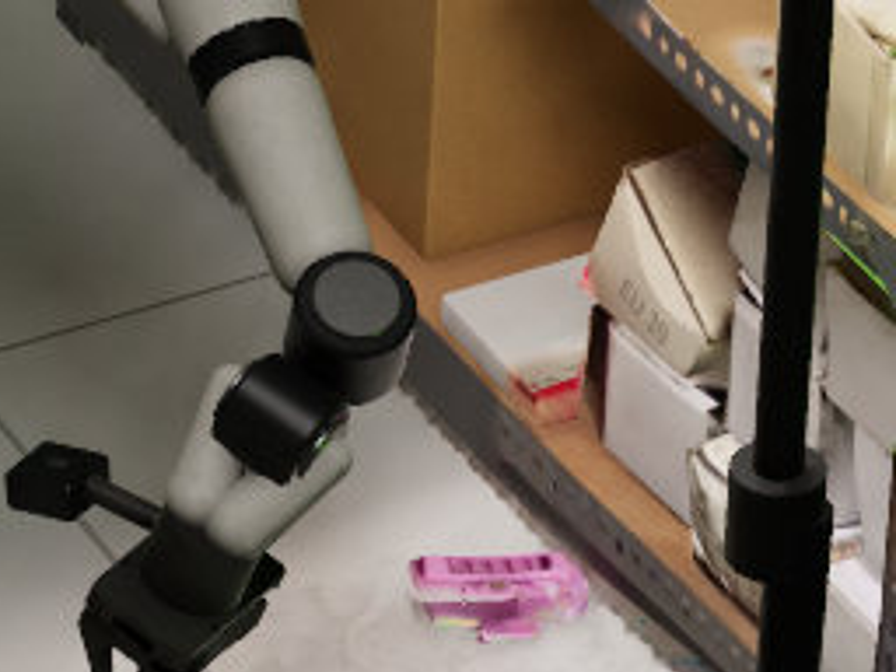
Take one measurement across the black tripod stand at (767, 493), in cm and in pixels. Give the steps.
Real size ≈ 3.9 cm
Endpoints: (728, 493), (825, 493)
Size in the image = 825 - 728 = 97 px
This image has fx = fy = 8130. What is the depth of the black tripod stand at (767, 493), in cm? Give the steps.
Distance from the camera = focal length · real size / size in the image = 8130 · 3.9 / 97 = 326.9 cm
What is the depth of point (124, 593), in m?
4.204
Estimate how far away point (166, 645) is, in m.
4.188
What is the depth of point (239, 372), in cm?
417.1
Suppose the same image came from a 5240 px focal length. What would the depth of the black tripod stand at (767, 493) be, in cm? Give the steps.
Distance from the camera = focal length · real size / size in the image = 5240 · 3.9 / 97 = 210.7 cm
